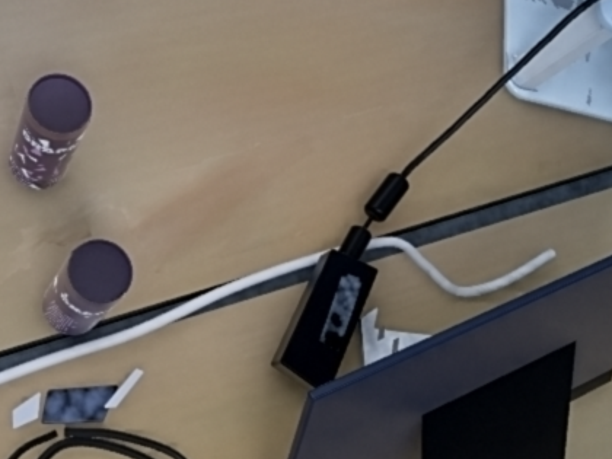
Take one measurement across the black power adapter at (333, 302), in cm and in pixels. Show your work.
True span ≈ 22.0 cm
Endpoints: (296, 384), (394, 172)
Apparent span = √((394 − 296)² + (384 − 172)²) = 234 px
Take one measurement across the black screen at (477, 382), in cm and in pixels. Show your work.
True span ≈ 20.3 cm
Endpoints: (362, 316), (566, 433)
Apparent span = √((566 − 362)² + (433 − 316)²) = 235 px
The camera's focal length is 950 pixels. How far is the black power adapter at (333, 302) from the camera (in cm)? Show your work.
Depth = focal length × true span / apparent span = 950 × 22.0 / 234 = 89.3 cm
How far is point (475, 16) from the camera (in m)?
0.992
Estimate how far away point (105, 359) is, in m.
0.790
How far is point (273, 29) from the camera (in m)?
0.912
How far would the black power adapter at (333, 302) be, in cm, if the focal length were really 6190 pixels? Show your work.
Depth = focal length × true span / apparent span = 6190 × 22.0 / 234 = 582.0 cm
